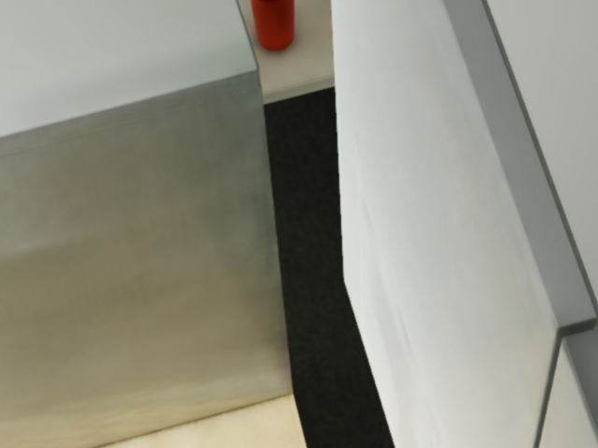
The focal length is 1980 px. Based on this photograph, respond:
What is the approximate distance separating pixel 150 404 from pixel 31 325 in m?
0.27

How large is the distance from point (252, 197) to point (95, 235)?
13.6 cm

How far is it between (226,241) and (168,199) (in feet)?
0.38

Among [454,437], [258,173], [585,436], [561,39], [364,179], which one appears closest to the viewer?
[585,436]

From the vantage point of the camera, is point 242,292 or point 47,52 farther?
point 242,292

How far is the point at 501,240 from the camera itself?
87.7 cm

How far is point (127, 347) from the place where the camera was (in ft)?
6.14

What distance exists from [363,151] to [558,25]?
0.43 m

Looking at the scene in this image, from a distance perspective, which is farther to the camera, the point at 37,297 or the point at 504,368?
the point at 37,297

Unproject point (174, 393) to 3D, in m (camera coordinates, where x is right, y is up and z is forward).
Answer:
(-0.126, -0.172, 2.004)

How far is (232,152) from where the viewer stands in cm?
158.8

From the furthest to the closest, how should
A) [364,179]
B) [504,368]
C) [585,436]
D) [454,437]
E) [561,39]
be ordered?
[364,179]
[454,437]
[504,368]
[561,39]
[585,436]

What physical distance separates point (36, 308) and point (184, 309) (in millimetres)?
154

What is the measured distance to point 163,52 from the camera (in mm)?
1493

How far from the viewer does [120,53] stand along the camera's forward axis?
1.49 m

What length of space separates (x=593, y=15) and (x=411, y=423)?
0.60 metres

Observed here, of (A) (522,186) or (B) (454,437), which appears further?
(B) (454,437)

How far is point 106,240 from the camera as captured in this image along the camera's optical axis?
1.66 m

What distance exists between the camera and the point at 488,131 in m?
0.84

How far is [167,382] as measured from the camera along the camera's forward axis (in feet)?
6.48

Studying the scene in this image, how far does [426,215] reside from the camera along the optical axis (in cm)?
108.6

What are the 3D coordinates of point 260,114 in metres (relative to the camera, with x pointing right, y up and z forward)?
(-0.030, 0.085, 1.547)

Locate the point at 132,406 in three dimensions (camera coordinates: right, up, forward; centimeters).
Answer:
(-16.9, -18.5, 200.4)
